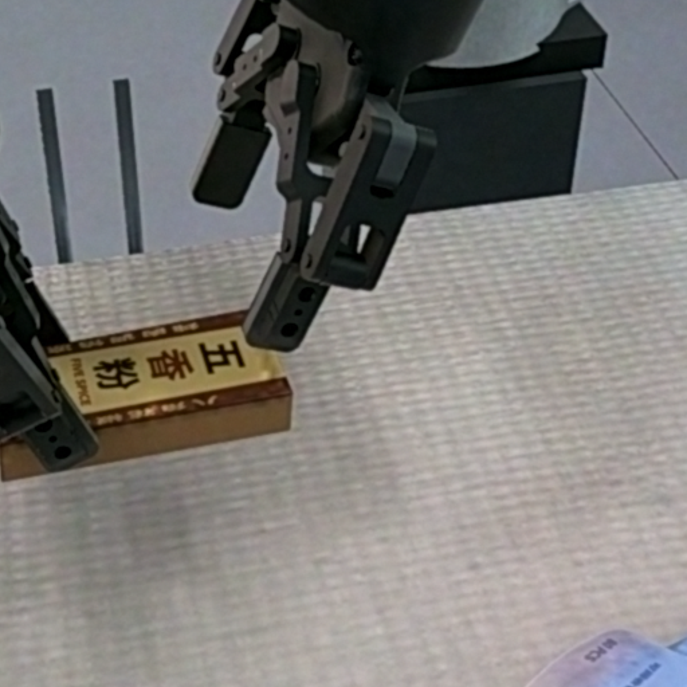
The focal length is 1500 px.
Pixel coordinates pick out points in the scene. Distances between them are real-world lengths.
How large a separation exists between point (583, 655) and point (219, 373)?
175 millimetres

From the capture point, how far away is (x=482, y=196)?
40.24 inches

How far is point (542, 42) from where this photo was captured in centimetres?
97.0

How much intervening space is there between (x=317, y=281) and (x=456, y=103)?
497 mm

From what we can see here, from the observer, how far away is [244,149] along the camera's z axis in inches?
23.43

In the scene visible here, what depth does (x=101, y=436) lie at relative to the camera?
1.862 ft

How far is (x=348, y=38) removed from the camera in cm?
48.7

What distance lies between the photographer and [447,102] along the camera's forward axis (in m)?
0.966

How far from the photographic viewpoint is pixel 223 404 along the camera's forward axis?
1.889 feet

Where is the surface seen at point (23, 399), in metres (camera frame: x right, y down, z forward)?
(-0.109, 0.019, 0.511)

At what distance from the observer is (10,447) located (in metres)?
0.558

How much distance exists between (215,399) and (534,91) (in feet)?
1.558

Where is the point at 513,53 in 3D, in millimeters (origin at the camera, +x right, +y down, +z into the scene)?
(108, -184, 958)

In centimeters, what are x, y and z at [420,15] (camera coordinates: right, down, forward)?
(2.5, -10.5, 48.5)

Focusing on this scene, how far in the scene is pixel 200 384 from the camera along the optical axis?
58.4 centimetres
